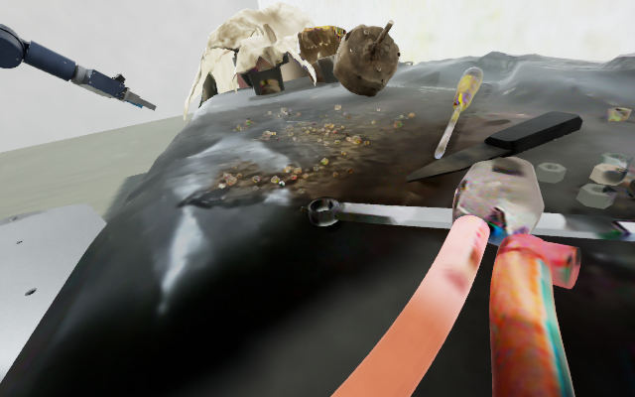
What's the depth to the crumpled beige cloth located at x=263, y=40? About 50.3cm.
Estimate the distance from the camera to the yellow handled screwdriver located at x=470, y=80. About 29.6cm.
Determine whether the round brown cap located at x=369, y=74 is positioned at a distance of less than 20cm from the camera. nope
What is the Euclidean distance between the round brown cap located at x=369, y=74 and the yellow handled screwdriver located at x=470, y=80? That's roughly 12.1cm.
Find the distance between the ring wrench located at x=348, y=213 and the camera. Maybe 14.3cm.
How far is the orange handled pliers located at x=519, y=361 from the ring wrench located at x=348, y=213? approx 9.0cm
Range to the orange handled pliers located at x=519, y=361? Estimated at 6.5cm.
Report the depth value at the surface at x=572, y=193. About 14.2cm from the camera.
